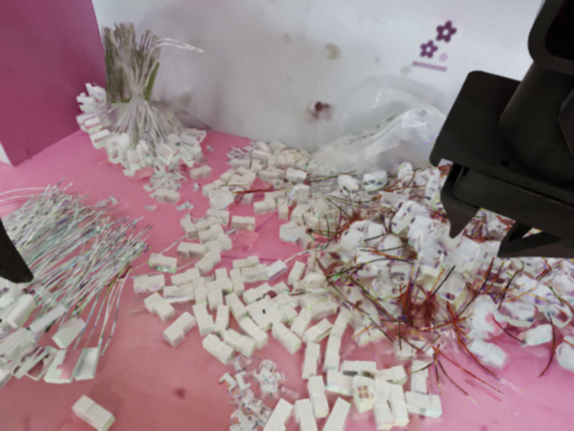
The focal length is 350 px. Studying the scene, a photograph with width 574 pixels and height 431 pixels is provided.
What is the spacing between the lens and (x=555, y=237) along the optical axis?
0.551 feet

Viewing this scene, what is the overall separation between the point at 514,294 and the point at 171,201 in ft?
1.161

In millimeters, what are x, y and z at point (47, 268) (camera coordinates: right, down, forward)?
(-209, 47, 302)

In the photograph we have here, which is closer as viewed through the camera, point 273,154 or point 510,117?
point 510,117

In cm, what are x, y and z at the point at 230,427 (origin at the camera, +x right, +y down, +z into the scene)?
(-3.7, 13.9, 22.7)

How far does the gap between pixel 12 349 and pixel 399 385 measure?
0.266m

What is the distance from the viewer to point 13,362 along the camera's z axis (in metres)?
0.230

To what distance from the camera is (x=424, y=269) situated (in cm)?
28.5

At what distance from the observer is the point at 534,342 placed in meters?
0.281

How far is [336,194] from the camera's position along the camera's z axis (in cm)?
40.7

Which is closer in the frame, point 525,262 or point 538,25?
point 538,25

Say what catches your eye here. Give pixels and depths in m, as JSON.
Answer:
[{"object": "cream connector", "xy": [101, 416], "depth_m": 0.219}]

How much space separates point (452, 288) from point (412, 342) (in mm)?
54

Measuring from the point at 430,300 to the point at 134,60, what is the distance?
375 millimetres

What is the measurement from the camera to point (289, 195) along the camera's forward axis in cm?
40.9

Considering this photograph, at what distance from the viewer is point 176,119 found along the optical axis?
0.503 m

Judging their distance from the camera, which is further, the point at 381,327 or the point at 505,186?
the point at 381,327

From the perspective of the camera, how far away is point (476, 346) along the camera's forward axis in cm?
27.7
